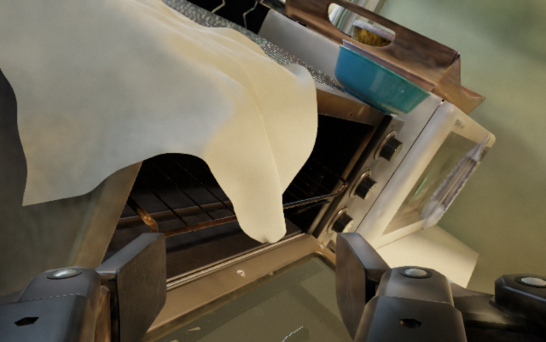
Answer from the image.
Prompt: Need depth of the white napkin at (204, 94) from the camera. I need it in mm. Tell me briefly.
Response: I'd estimate 159 millimetres.

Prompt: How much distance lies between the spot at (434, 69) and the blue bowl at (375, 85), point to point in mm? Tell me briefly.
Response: ~262 millimetres

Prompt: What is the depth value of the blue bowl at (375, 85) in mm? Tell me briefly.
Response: Around 398 millimetres.

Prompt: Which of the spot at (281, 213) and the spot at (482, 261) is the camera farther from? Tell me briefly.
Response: Farther: the spot at (482, 261)

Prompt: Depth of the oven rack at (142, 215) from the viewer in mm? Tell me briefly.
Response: That's 216 millimetres.

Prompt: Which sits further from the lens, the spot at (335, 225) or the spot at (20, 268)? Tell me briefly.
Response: The farther one is the spot at (335, 225).

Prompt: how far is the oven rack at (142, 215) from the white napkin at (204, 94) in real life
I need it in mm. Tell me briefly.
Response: Best guess: 91 millimetres.

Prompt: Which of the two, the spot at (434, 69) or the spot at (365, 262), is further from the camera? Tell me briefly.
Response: Farther: the spot at (434, 69)

